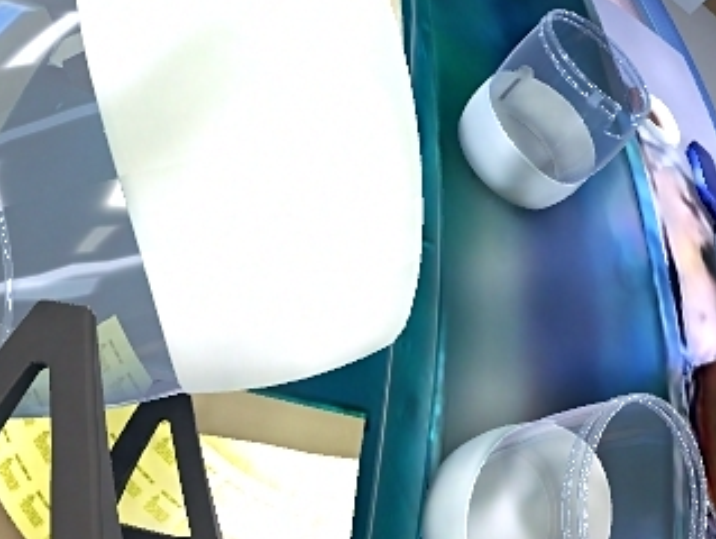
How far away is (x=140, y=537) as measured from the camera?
16.7cm

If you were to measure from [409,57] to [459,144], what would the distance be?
0.444 feet

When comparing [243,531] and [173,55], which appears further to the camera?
[243,531]

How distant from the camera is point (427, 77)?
626mm

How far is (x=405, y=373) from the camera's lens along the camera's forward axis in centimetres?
44.2

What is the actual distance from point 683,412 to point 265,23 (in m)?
0.709

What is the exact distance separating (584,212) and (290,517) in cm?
53.4

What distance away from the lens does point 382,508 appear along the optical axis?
15.15 inches

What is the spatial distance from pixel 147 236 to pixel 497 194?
54.2cm

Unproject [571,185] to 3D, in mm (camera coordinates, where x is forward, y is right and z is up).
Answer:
(560, 240, 98)

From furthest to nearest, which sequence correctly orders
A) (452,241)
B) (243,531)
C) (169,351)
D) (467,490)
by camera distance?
(452,241)
(467,490)
(243,531)
(169,351)

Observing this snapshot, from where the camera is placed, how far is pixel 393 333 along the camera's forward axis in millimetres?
150

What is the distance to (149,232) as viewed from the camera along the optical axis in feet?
0.338

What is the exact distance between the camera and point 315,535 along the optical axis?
1.151ft

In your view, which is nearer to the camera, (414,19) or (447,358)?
(447,358)

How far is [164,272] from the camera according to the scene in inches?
4.24

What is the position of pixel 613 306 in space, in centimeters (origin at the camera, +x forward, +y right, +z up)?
(60.9, 32.1, -3.9)

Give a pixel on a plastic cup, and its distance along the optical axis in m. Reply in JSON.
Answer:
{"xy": [5, 151], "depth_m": 0.091}
